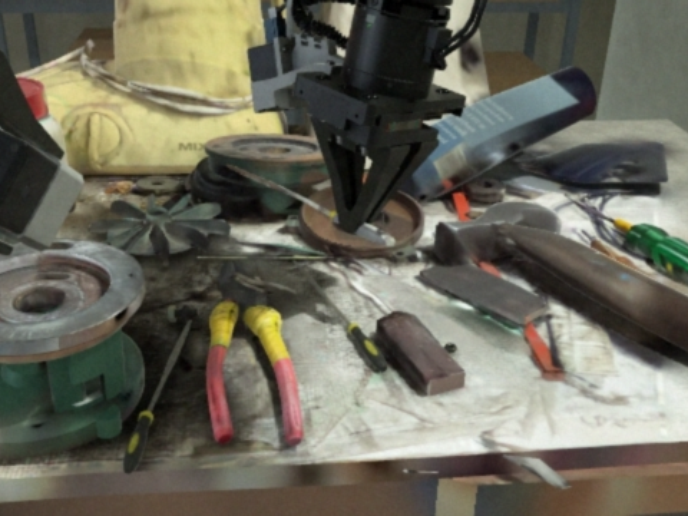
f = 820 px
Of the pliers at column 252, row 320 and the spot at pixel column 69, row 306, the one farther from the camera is the pliers at column 252, row 320.
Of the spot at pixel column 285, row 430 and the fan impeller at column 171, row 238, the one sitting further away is the fan impeller at column 171, row 238.
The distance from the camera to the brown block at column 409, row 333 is 54.1 cm.
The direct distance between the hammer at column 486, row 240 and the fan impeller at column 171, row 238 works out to 25.4 cm.
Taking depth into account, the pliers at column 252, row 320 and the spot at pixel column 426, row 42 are 21.2 cm apart.
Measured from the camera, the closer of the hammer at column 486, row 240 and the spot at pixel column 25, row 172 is the spot at pixel column 25, row 172.
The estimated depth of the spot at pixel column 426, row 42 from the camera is 48.2 cm.
